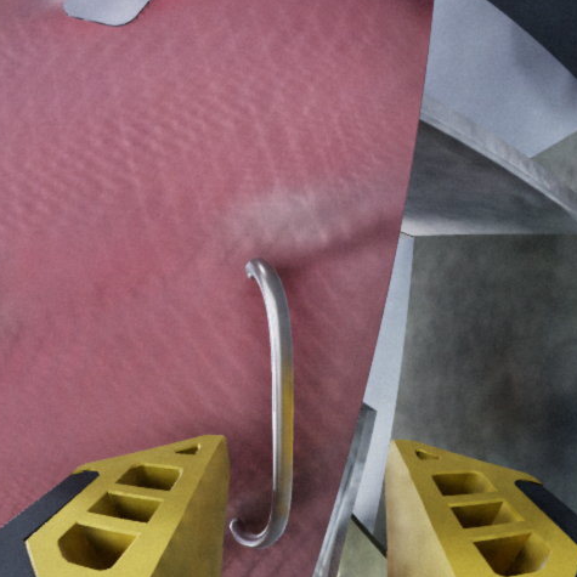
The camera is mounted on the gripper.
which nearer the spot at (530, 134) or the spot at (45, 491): the spot at (45, 491)
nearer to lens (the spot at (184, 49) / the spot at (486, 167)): the spot at (184, 49)
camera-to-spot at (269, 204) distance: 107 mm
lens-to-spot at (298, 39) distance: 106 mm
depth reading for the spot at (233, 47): 100 mm
